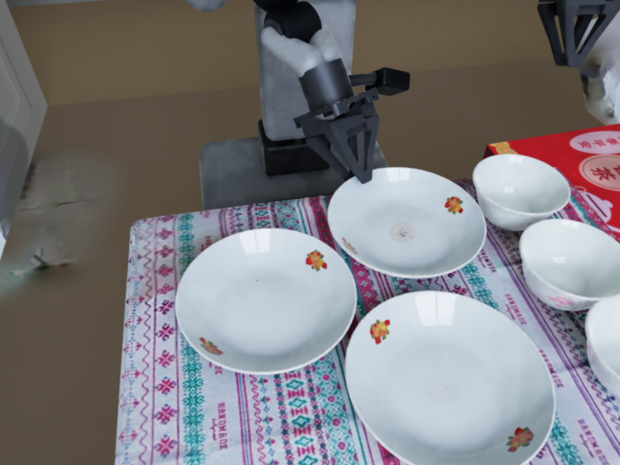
What's the range from the camera to the white bowl located at (x=507, y=182)? Answer in a sentence.
=> From the viewpoint of this photo, the white bowl located at (x=507, y=182) is 0.645 meters away.
What is the depth value of point (x=411, y=211)? Tell me briefly.
=> Point (x=411, y=211) appears at a camera distance of 0.632 meters.
How far away from the viewer does the white deep plate located at (x=380, y=215) sit? Answer in a sentence.
=> Seen from the camera, the white deep plate located at (x=380, y=215) lies at a depth of 0.627 meters.
Point (x=484, y=459) is it farther from camera than point (x=533, y=268)? (Y/N)
=> N
How far from the camera would you say point (x=307, y=126) is? Answer in a sentence.
=> From the look of it, point (x=307, y=126) is 0.619 meters from the camera.
The white deep plate located at (x=380, y=215) to the white bowl located at (x=507, y=182), how far? Answer in a sentence.
=> The distance separating the white deep plate located at (x=380, y=215) and the white bowl located at (x=507, y=182) is roughly 0.166 meters.
Tell me how far into the scene point (x=415, y=402) sits, measured from the camera. Tell me briefly.
=> The distance from the camera to point (x=415, y=402) is 0.459 meters.
